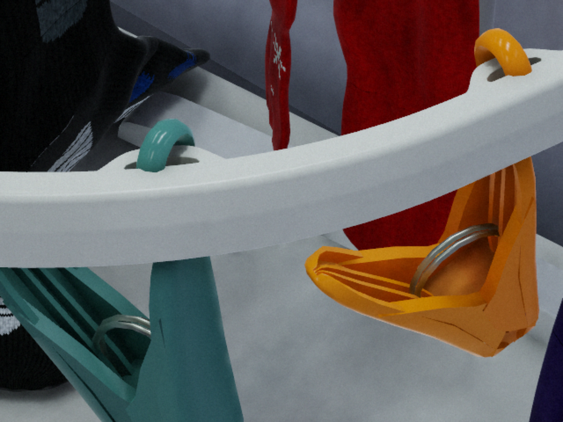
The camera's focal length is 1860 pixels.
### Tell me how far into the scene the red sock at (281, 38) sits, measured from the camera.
about 28.4 in

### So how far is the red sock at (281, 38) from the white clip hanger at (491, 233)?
about 15.8 in

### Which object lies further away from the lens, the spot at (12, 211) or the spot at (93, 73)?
the spot at (93, 73)

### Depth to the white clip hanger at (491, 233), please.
about 12.9 in

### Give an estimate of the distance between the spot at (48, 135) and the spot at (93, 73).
about 1.3 in

